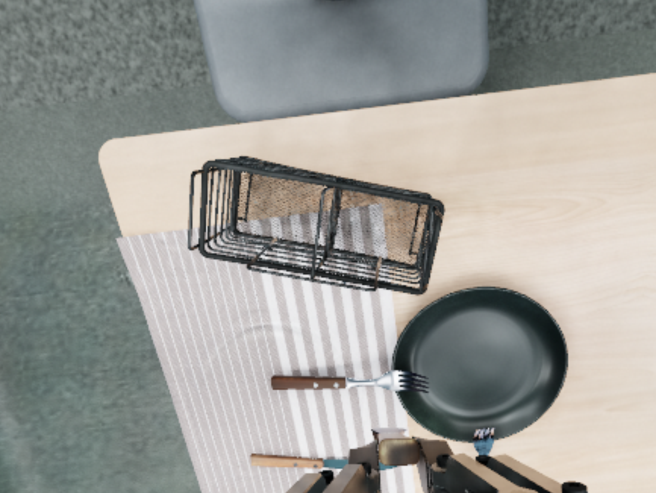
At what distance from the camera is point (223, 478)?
2.092ft

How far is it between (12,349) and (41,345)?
82 mm

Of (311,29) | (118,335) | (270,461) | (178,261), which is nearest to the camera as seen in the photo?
(178,261)

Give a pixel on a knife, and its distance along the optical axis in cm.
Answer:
[261,457], 61.2 cm

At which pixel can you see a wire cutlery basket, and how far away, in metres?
(397, 194), 0.396 metres

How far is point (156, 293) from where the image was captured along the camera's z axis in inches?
22.96

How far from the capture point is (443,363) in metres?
0.547

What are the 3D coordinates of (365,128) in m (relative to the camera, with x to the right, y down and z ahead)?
(0.046, -0.121, 0.508)

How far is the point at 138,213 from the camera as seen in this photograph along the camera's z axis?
1.849ft

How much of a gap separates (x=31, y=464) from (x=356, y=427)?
51.45 inches

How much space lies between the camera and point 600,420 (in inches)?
21.55

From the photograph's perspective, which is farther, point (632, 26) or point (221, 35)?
point (632, 26)

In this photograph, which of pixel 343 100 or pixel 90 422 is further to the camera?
pixel 90 422

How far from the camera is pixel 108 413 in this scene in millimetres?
1359

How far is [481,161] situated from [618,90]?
155 millimetres

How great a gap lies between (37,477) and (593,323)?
162.3 centimetres

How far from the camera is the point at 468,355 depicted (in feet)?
1.774

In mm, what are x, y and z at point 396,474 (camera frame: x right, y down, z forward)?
(98, 320, 603)

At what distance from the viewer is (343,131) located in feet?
1.680
